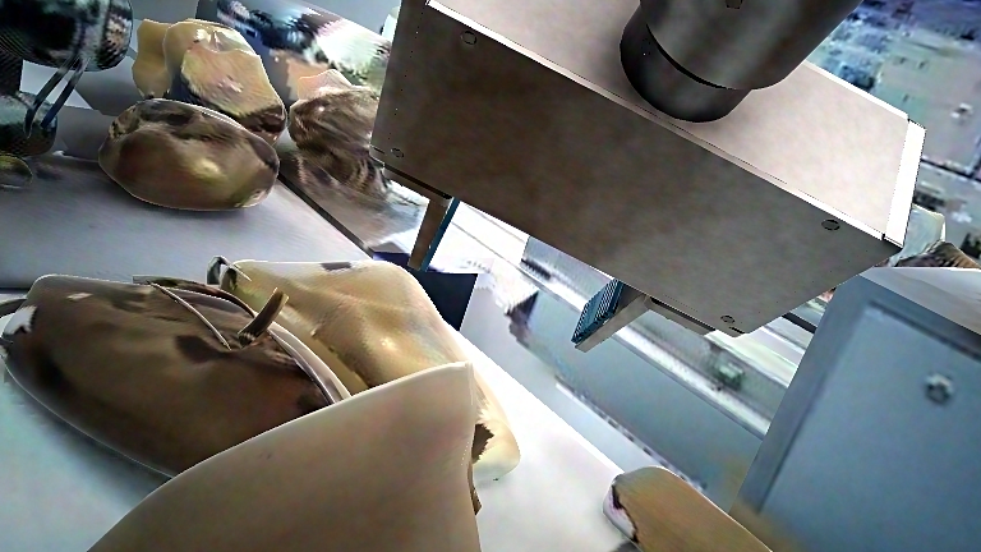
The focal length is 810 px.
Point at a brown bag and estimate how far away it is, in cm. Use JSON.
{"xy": [228, 178], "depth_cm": 148.6}
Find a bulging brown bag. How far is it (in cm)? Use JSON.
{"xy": [166, 414], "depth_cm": 81.7}
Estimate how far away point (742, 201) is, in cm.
21.9
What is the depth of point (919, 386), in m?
0.871
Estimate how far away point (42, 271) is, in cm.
114.9
